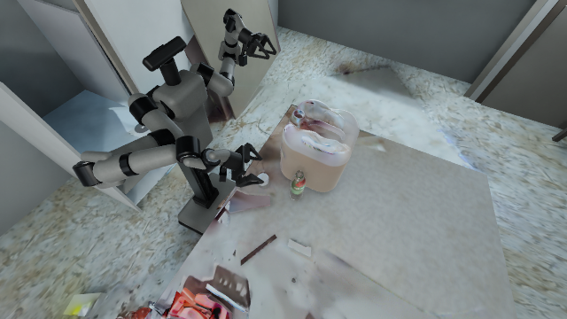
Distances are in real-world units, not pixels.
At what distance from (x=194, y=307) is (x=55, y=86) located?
79.88 inches

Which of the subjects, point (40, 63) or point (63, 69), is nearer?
point (40, 63)

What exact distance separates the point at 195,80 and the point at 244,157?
43.5cm

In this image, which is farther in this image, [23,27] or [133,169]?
[23,27]

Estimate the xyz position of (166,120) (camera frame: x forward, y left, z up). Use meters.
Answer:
(0.863, 0.427, 0.140)

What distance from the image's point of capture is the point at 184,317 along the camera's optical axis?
729 millimetres

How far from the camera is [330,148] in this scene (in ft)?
2.81

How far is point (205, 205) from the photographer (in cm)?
177.3

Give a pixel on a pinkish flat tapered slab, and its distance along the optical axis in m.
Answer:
[247, 200], 1.018 m

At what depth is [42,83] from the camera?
1.70 metres

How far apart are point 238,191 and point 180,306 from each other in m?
0.45

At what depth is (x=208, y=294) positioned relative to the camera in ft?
2.64

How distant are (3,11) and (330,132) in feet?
6.72

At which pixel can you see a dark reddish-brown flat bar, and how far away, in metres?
(260, 248), 0.915 metres

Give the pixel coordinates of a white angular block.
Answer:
(304,248)

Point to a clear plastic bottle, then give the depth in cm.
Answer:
(297,178), 91.6 cm

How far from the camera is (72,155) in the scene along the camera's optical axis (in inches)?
54.54

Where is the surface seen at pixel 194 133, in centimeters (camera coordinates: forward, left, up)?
(110.1, 41.3, 12.1)

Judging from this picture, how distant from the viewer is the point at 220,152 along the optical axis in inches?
26.52

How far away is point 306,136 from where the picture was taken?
2.859 feet

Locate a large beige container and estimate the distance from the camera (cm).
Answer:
(319, 147), 86.4 cm

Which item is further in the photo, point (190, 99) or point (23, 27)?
point (23, 27)
